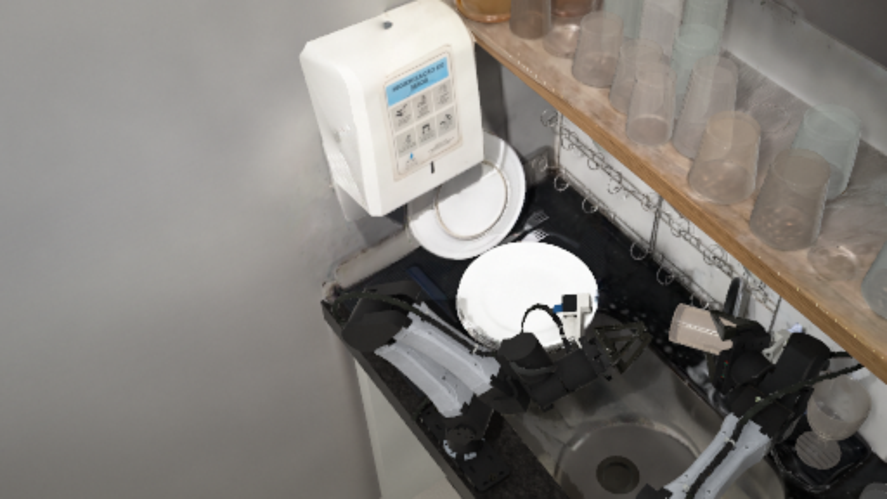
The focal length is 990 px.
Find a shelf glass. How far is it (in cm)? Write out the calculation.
Pixel: (804, 198)
Opposite edges: (777, 247), (809, 151)
Span in the image = sqrt((809 - 777)**2 + (247 - 151)**2) = 101 px
Physical span ~ 13.4 cm
Depth = focal length * physical span / span in the image = 990 * 13.4 / 101 = 131.3 cm
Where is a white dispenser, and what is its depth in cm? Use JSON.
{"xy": [404, 63], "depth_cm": 164.5}
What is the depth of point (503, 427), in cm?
184.0
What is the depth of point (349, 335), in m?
1.588
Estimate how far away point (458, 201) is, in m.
2.033
